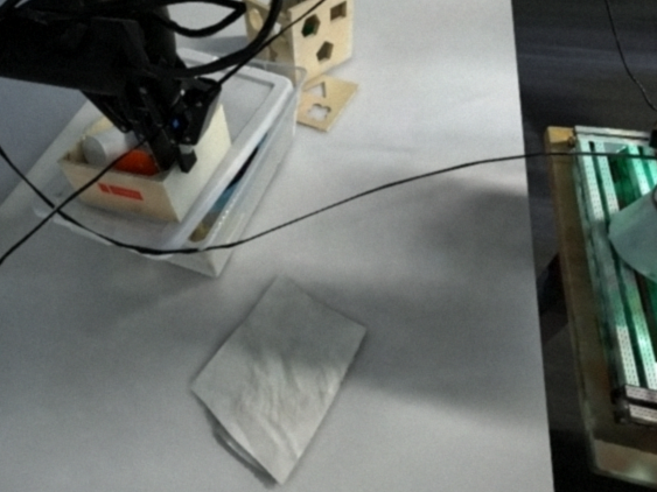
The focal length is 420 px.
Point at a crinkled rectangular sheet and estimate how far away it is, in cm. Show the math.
Location: (282, 391)
Edge pixels: (229, 445), (318, 303)
Size in pixels = sqrt((318 - 229)**2 + (445 - 303)**2) = 168 px
Real size ~ 17.9 cm
Depth = focal length * real size / size in pixels = 420 * 17.9 / 168 = 44.7 cm
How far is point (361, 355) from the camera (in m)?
0.473
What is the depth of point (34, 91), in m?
0.689
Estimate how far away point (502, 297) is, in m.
0.498
